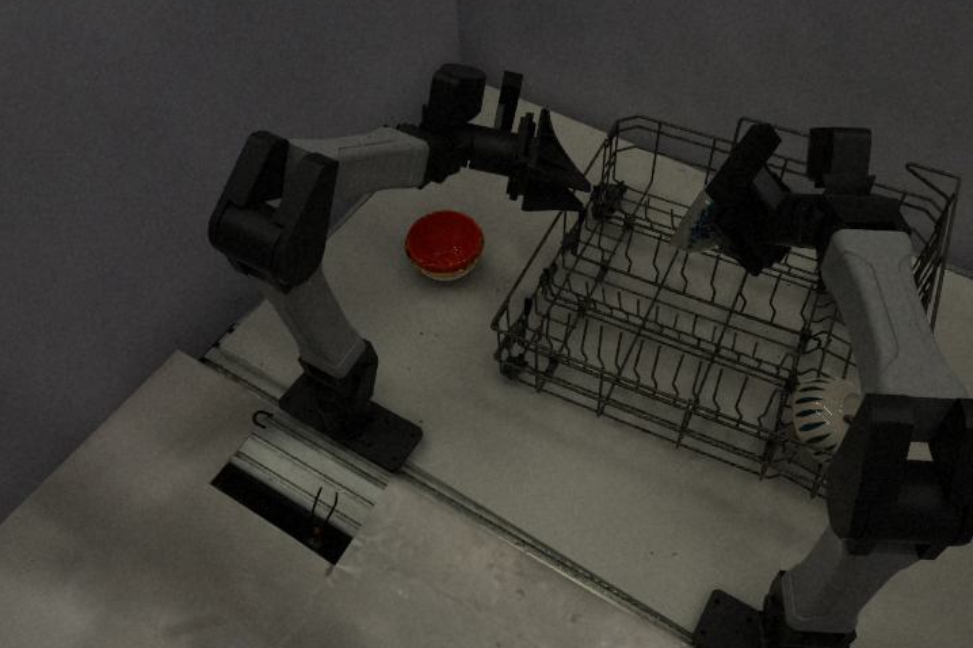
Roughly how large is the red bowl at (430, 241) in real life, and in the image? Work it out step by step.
Actual size ≈ 11.1 cm
Edge pixels: (406, 241), (480, 241)
Apparent size = 480 - 406 = 74 px
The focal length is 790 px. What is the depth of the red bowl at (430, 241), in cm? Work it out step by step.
Depth = focal length × actual size / apparent size = 790 × 11.1 / 74 = 118.5 cm
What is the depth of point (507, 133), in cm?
100.3
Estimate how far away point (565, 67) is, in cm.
138.8
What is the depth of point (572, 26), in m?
1.316
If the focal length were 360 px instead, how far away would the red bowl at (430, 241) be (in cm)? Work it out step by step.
Depth = focal length × actual size / apparent size = 360 × 11.1 / 74 = 54.0 cm
